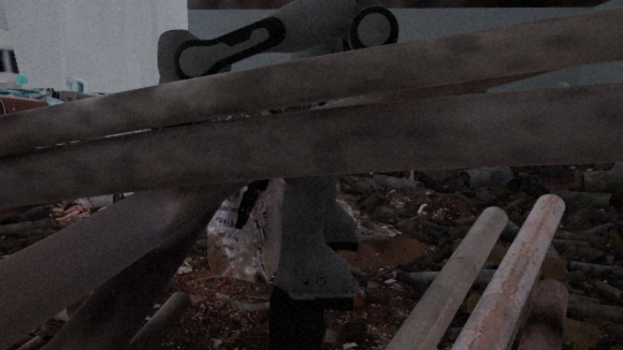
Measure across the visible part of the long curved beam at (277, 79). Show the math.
Physical size ≈ 7.2 cm
Edges: (275, 63), (282, 107)
Apparent size = √((282 - 275)² + (107 - 63)²) = 45 px
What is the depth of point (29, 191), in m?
0.859
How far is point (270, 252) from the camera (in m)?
1.551
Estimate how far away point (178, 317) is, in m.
1.127
